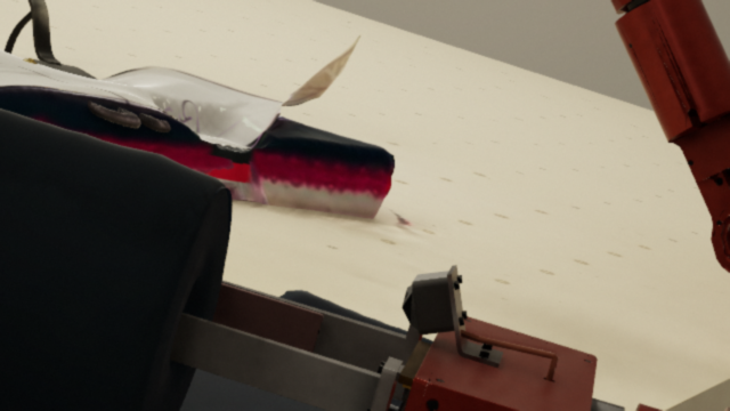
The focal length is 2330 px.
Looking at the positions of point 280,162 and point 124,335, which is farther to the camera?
point 280,162

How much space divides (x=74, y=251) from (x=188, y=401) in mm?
209

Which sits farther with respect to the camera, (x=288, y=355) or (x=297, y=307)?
(x=297, y=307)

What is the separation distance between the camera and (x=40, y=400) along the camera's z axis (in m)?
0.938

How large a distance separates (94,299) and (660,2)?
2.323 ft

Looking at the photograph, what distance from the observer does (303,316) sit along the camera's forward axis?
3.512ft

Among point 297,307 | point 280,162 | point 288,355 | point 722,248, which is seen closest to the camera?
point 288,355

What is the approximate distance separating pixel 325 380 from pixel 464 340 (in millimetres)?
77

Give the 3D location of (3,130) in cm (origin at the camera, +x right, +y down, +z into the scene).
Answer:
(-15.0, -3.1, 96.9)

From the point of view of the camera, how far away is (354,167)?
1.899 m

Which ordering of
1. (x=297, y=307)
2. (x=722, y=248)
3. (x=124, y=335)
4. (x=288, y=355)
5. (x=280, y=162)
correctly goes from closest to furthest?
1. (x=124, y=335)
2. (x=288, y=355)
3. (x=297, y=307)
4. (x=722, y=248)
5. (x=280, y=162)

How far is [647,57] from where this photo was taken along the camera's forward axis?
1.545m

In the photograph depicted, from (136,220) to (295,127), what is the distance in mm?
972

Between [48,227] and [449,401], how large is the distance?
176 mm

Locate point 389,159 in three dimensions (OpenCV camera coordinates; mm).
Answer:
(20, -38, 1919)

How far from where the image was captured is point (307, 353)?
0.983 meters

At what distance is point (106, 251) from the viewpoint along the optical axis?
928 millimetres

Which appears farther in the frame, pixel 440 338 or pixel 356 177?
pixel 356 177

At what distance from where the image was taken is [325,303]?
1.383m

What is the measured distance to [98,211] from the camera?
938mm

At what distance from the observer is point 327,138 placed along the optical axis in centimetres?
190.0

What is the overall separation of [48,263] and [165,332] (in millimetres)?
55

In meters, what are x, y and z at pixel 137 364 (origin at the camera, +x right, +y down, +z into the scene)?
(-0.090, 0.063, 0.923)
